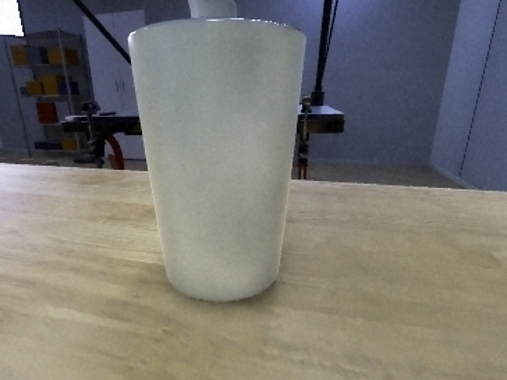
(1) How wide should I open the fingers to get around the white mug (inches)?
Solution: 2.7
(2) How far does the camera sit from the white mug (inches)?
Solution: 5.1
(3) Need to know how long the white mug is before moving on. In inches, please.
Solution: 4.9
